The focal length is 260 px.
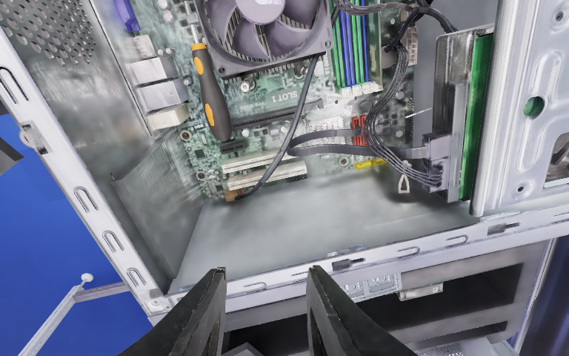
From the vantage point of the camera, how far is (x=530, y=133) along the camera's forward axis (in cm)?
14.3

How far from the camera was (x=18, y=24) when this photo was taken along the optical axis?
0.374 feet

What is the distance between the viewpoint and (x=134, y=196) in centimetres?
15.8

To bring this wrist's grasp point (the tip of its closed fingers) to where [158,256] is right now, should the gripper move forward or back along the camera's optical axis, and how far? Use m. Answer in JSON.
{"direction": "forward", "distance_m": 0.083}

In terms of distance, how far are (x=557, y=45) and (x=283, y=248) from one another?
19.2 cm

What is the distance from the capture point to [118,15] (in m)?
0.20

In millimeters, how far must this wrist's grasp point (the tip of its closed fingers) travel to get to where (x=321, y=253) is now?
95

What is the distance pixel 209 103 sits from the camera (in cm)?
22.6

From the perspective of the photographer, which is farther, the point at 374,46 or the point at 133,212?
the point at 374,46

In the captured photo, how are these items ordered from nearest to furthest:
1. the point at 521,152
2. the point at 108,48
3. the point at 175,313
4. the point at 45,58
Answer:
the point at 175,313 < the point at 45,58 < the point at 521,152 < the point at 108,48

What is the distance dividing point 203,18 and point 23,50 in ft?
0.30

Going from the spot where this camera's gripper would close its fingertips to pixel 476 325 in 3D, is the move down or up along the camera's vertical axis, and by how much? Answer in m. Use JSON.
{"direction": "down", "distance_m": 0.240}

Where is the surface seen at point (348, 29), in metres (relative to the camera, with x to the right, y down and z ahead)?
(0.056, -0.129, 0.222)

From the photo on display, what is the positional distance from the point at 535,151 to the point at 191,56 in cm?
25.9

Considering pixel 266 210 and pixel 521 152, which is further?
pixel 266 210

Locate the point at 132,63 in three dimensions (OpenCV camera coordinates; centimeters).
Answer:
(-11.9, -8.9, 19.9)

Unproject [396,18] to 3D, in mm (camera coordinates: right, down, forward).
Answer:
(99, -142, 227)

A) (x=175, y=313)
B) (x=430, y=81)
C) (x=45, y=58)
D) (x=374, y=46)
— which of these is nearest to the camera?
(x=175, y=313)

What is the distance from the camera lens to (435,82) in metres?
0.15

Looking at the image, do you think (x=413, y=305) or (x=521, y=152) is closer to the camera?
(x=521, y=152)

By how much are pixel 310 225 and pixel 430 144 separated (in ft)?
0.35

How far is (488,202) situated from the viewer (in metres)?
0.16

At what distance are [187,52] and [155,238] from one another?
16.1cm

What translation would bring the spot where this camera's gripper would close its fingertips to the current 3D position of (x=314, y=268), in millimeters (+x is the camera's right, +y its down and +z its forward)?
(17, -7, -7)

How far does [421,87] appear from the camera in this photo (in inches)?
10.52

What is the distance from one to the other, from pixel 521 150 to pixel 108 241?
234mm

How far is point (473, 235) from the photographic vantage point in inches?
6.09
